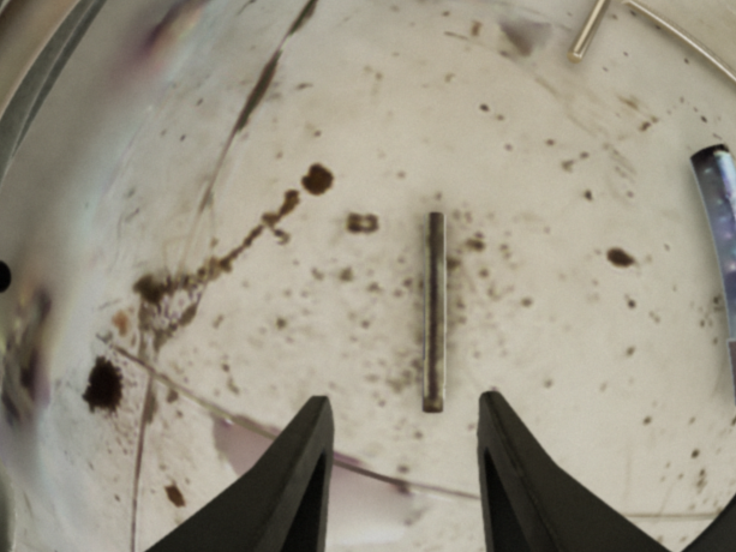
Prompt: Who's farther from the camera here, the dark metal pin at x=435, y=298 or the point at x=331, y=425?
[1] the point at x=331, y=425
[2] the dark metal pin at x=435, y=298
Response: [2]

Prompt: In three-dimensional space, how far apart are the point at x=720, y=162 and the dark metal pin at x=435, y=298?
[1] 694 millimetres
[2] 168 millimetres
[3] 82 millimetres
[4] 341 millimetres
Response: [2]

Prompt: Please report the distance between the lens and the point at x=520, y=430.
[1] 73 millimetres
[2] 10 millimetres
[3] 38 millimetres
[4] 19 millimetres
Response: [1]

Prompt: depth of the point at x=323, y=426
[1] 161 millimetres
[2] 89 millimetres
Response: [2]

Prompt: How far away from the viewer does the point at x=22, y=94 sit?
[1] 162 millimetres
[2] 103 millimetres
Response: [2]

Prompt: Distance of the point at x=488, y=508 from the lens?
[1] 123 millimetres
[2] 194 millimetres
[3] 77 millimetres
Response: [3]

